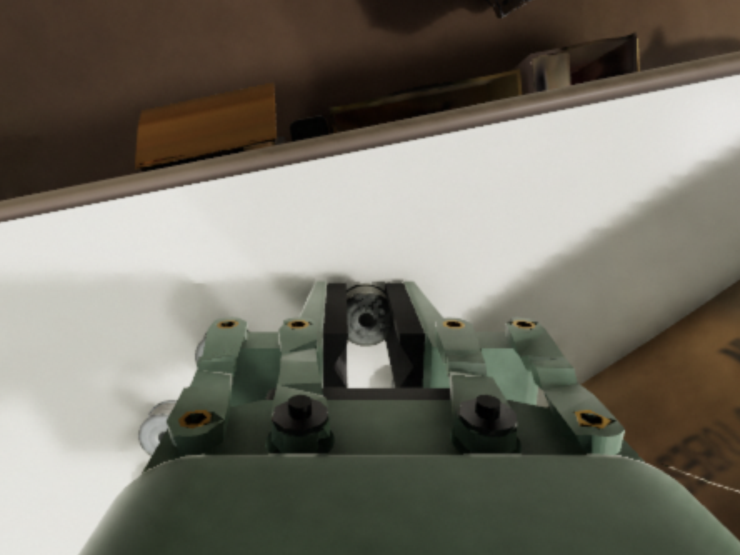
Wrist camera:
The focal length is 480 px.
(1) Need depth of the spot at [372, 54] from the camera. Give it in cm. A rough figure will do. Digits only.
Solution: 96
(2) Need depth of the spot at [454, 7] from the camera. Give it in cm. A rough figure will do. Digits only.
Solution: 94
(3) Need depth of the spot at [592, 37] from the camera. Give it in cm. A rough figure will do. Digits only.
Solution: 98
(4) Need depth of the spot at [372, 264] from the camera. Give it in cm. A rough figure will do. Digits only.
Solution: 19
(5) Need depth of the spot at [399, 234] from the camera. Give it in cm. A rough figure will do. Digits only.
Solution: 19
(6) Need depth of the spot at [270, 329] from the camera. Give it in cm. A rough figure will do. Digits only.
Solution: 20
